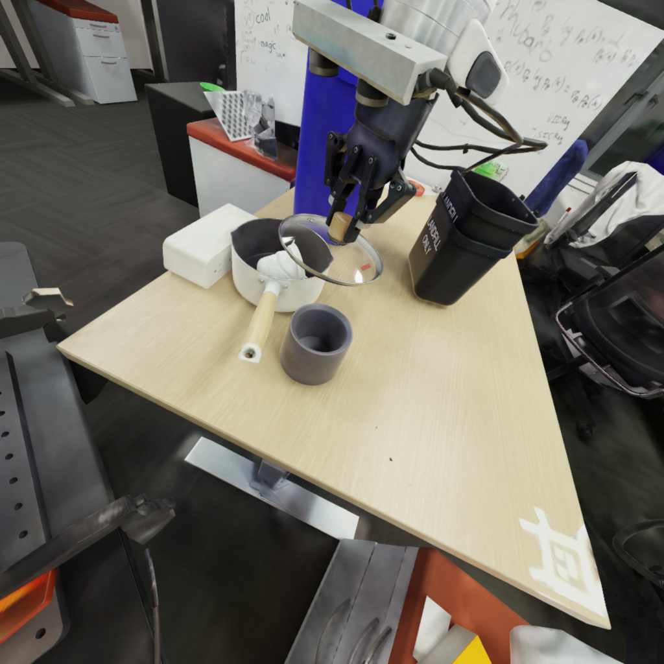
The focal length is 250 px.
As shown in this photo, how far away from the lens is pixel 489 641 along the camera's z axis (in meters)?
0.392

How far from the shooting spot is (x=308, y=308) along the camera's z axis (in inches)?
13.86

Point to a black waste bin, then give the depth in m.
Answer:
(441, 262), 0.477 m

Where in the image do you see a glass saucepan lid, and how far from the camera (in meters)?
[300, 242], 0.345 meters

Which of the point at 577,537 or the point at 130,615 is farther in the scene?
the point at 577,537

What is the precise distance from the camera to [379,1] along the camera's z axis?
0.323m

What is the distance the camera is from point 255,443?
30.2cm

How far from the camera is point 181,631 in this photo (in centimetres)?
66.4

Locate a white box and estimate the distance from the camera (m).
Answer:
(198, 258), 0.382 m

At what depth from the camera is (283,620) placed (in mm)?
725

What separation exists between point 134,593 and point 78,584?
0.047m

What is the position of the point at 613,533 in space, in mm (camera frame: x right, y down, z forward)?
(1295, 930, 1162)

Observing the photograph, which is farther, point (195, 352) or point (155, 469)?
point (155, 469)

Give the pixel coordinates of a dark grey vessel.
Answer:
(307, 360)

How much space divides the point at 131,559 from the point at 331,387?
26.9 cm

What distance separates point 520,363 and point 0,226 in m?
2.221

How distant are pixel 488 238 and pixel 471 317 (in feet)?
0.684

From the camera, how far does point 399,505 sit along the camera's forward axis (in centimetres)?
30.5

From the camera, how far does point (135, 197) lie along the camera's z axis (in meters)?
1.643

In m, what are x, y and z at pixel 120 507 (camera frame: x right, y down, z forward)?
(-0.180, 0.149, 0.215)

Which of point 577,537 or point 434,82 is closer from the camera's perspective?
point 434,82
